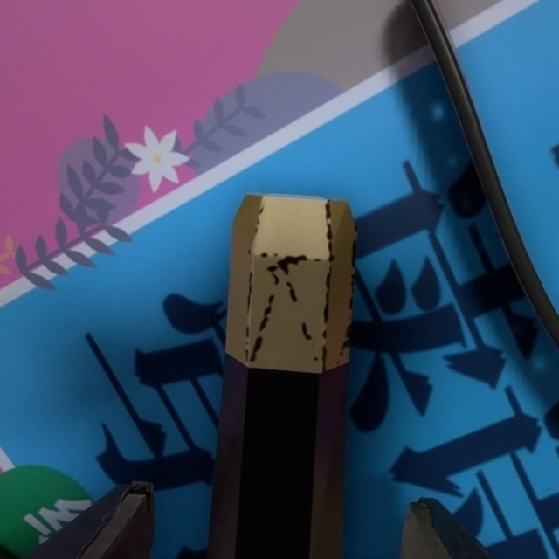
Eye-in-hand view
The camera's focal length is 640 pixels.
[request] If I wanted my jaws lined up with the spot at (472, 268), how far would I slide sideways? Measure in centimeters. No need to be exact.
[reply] 3 centimeters right
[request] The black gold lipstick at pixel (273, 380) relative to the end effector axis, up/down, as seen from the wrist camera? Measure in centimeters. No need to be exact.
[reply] 2 centimeters up
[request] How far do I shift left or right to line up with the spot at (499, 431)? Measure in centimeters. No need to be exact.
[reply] 4 centimeters right
